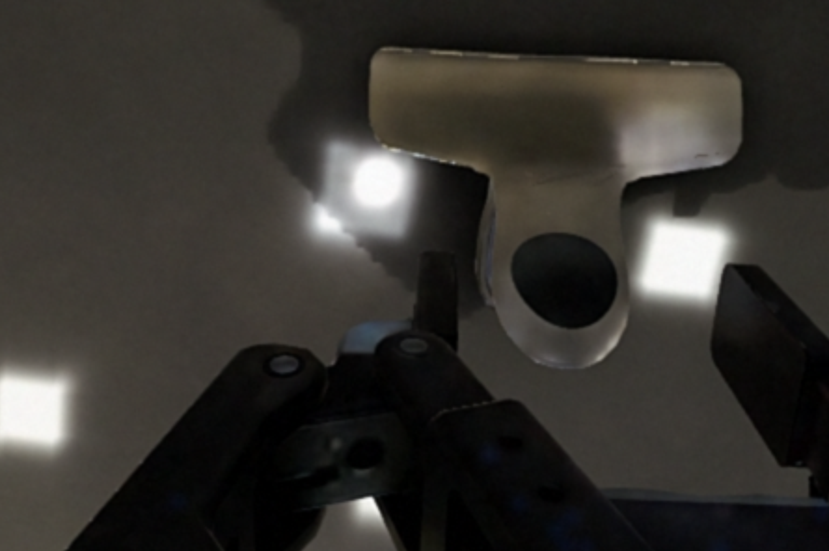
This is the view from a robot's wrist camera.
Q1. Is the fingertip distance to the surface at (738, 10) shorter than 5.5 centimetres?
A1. no

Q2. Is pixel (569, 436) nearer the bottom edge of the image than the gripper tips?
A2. yes

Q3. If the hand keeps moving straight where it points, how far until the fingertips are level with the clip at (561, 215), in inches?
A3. 0.6 inches

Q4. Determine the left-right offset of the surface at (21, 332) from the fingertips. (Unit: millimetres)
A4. left by 145 millimetres

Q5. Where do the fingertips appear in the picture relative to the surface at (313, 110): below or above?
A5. below

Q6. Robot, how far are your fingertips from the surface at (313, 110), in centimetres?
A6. 8.2 centimetres

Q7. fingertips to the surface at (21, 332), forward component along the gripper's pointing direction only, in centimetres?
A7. 4.5 centimetres

